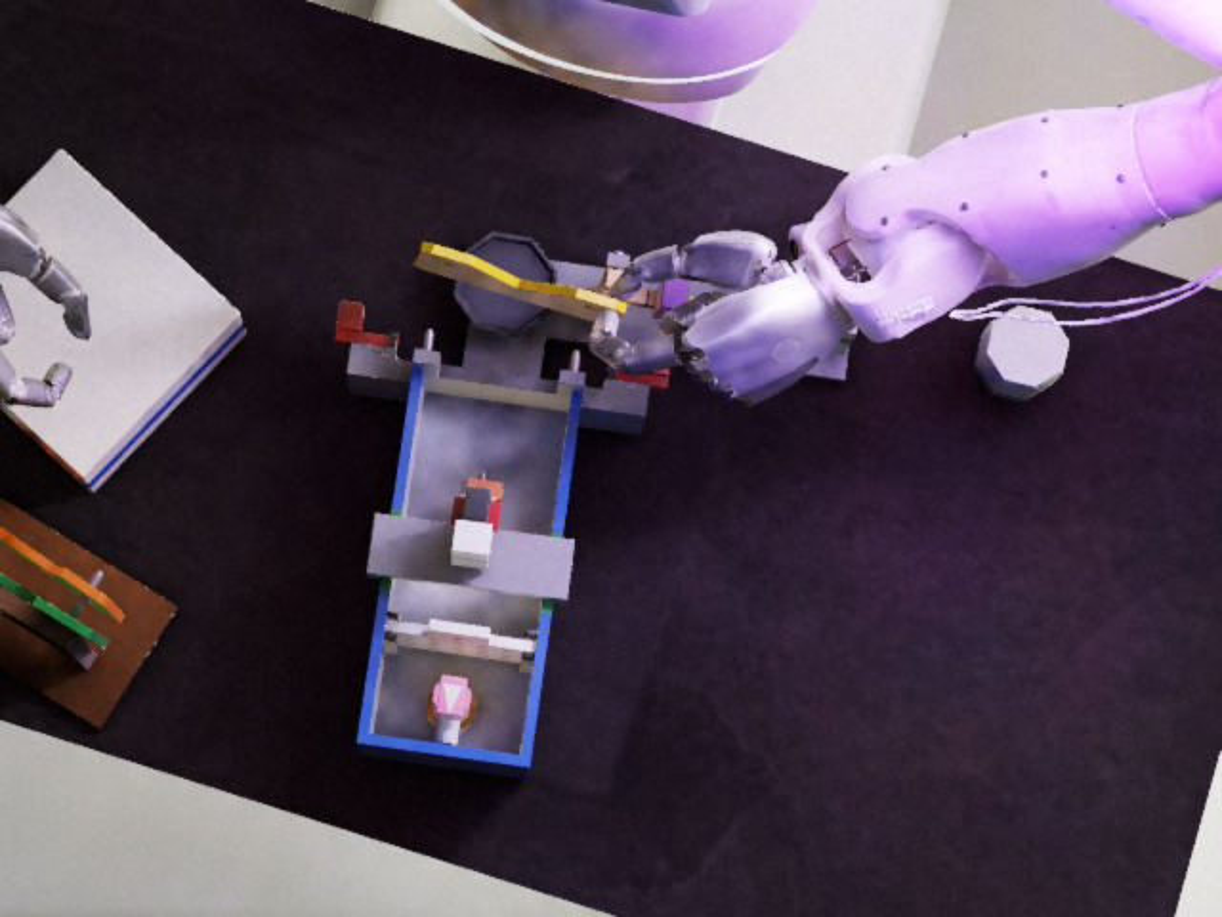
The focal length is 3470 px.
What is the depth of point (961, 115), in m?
3.479
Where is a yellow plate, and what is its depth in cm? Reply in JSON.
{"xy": [468, 270], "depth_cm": 245.1}
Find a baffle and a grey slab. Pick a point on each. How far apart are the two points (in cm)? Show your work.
Baffle: at (442, 633), depth ~ 247.3 cm
Grey slab: at (442, 556), depth ~ 250.3 cm
Gap across the image ~ 5.4 cm
Depth gap = 250.3 - 247.3 = 3.0 cm
Total distance = sqrt(gap across the image**2 + depth gap**2) = sqrt(5.4**2 + 3.0**2) = 6.2 cm
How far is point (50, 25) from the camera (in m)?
2.686
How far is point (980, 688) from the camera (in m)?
2.635
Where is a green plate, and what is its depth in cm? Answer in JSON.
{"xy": [94, 637], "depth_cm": 246.1}
